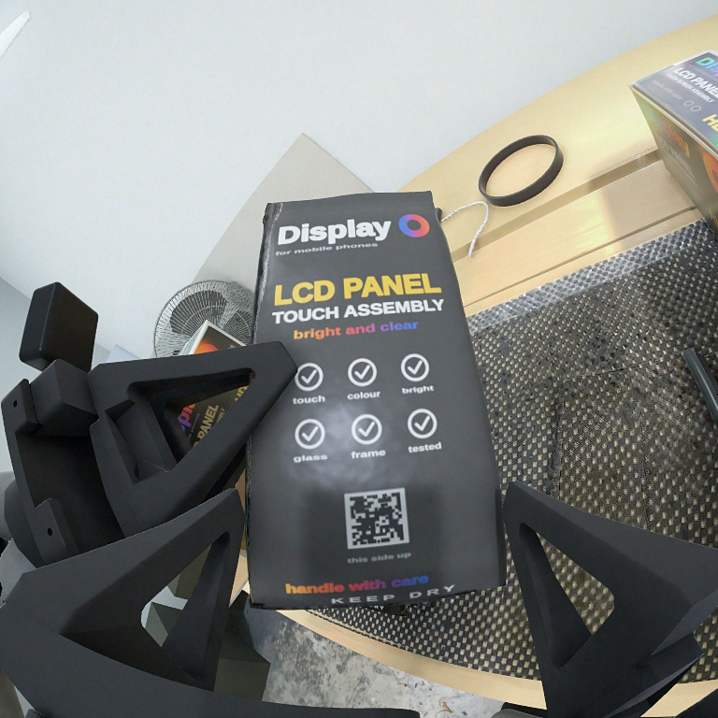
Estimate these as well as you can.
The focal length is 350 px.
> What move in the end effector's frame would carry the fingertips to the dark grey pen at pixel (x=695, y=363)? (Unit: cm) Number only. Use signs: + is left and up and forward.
[-20.7, 2.8, 5.7]
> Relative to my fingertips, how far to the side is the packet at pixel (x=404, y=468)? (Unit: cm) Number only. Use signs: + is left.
-1.1
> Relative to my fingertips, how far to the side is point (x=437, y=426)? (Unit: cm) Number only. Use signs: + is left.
-2.3
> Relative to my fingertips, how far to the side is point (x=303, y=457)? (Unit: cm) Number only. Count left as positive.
2.5
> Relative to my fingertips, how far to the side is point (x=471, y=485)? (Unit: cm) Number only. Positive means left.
-3.6
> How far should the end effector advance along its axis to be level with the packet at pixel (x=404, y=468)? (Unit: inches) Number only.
0.6
